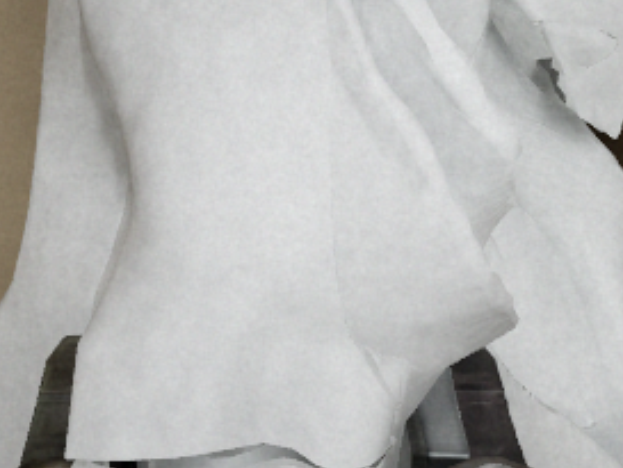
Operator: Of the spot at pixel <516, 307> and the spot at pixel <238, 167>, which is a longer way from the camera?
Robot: The spot at pixel <516, 307>, by depth.
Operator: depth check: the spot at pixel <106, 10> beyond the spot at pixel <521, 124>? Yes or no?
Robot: No
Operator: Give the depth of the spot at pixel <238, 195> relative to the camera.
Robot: It's about 12.8 cm away.
